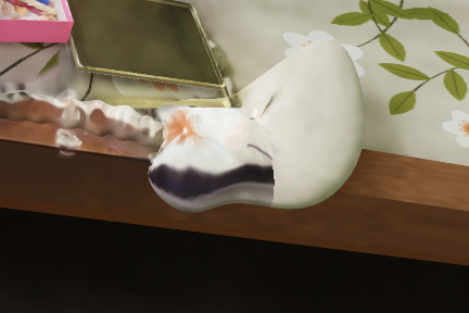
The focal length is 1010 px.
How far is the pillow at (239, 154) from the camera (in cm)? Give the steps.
Actual size ≈ 32.1 cm
Opposite edges: (155, 190), (363, 102)
Apparent size = √((363 - 155)² + (190 - 102)²) = 226 px
Distance from the camera = focal length × actual size / apparent size = 1010 × 32.1 / 226 = 143.5 cm
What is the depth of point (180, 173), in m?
1.298
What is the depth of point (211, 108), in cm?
135.1
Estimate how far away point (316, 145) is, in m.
1.349
